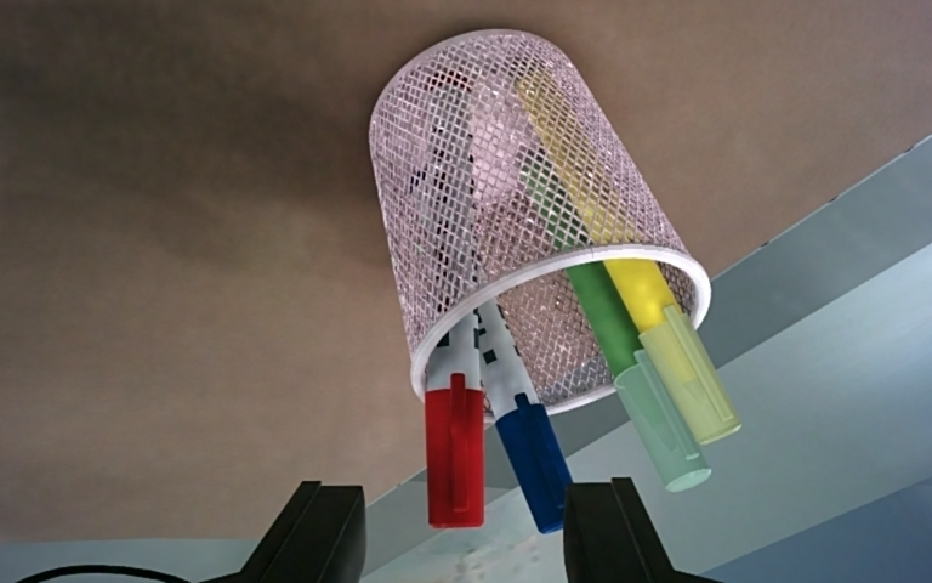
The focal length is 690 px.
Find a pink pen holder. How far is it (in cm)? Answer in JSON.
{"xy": [492, 148], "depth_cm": 26.1}
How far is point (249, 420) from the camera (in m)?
0.39
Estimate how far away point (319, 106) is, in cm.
22.8
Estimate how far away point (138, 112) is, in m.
0.21
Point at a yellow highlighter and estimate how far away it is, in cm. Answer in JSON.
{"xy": [680, 363], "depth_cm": 19.9}
